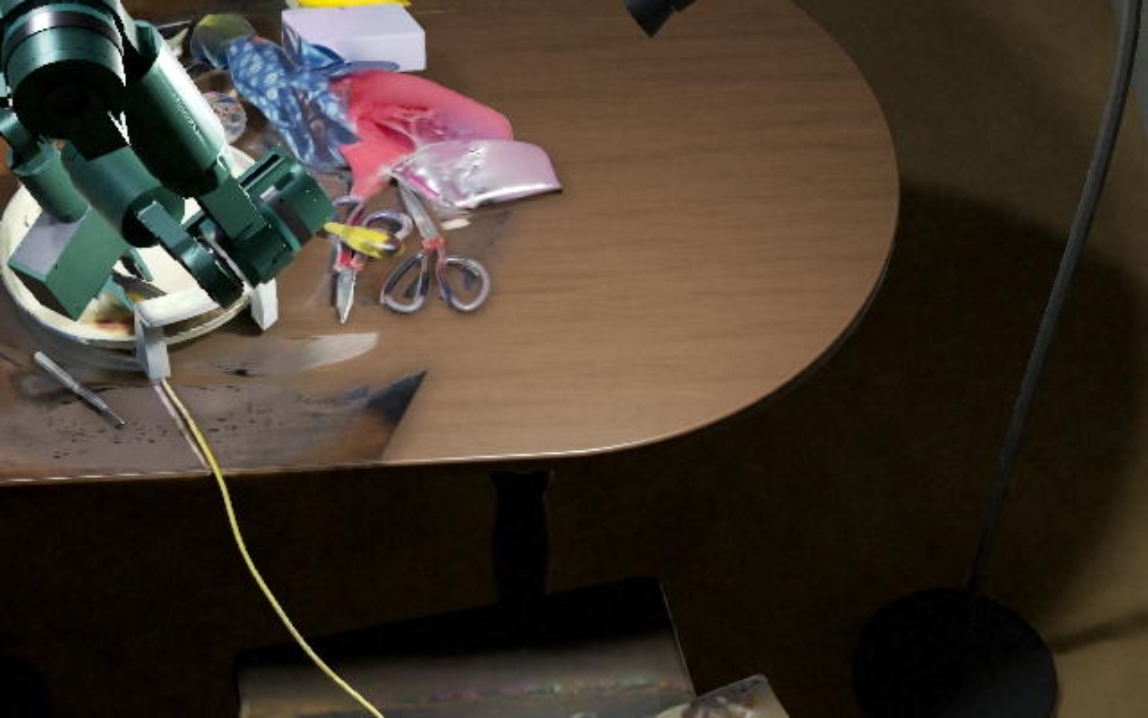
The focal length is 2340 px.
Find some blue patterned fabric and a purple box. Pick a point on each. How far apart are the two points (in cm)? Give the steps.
Blue patterned fabric: at (330, 133), depth: about 243.9 cm
Purple box: at (352, 42), depth: about 247.0 cm
Gap across the image: about 10.1 cm
Depth gap = 247.0 - 243.9 = 3.1 cm
Straight-line distance = sqrt(gap across the image^2 + depth gap^2) = sqrt(10.1^2 + 3.1^2) = 10.6 cm
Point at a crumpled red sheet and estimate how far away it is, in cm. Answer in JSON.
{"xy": [388, 97], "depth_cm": 245.3}
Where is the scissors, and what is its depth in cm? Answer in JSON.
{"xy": [347, 288], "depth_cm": 237.0}
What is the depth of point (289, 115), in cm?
246.7
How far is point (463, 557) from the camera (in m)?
3.091
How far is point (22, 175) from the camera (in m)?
2.052
